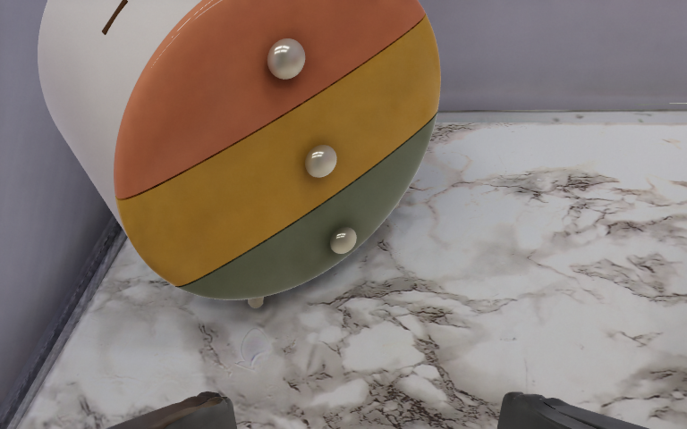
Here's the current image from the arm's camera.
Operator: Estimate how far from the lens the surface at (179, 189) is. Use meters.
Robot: It's about 0.313 m away.
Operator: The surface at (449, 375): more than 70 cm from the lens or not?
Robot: No
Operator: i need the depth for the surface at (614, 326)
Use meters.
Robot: Approximately 0.390 m.
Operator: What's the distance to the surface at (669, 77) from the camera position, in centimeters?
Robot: Somewhere near 51.6 cm.
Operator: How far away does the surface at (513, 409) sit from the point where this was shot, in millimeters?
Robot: Approximately 95 mm.
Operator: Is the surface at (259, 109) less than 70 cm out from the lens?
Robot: Yes
